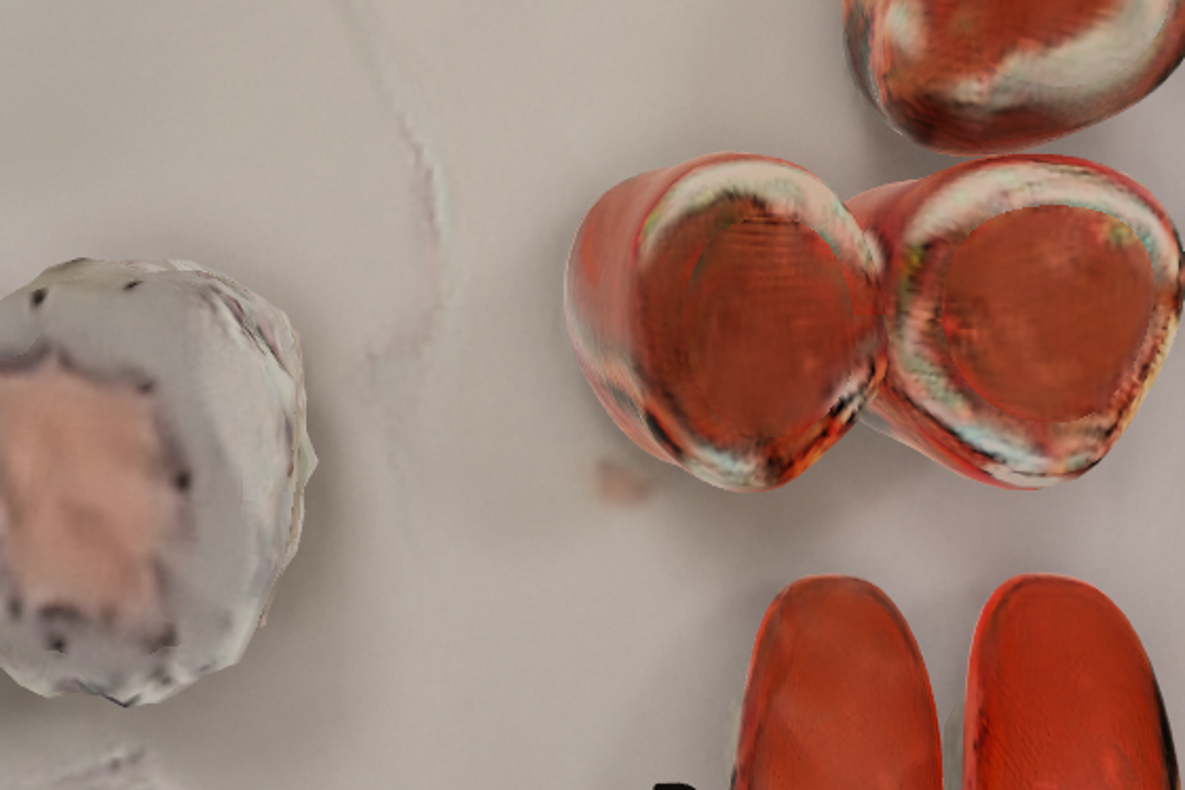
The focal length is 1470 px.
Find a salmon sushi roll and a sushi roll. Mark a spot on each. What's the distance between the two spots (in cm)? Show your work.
Salmon sushi roll: at (1004, 288), depth ~ 15.4 cm
Sushi roll: at (151, 431), depth ~ 14.5 cm
Difference in the image plane ~ 8.8 cm
Depth difference = 15.4 - 14.5 = 0.9 cm
Total distance = sqrt(difference in the image plane**2 + depth difference**2) = sqrt(8.8**2 + 0.9**2) = 8.8 cm
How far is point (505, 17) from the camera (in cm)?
18.3
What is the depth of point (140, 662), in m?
0.15
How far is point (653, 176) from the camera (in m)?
0.17
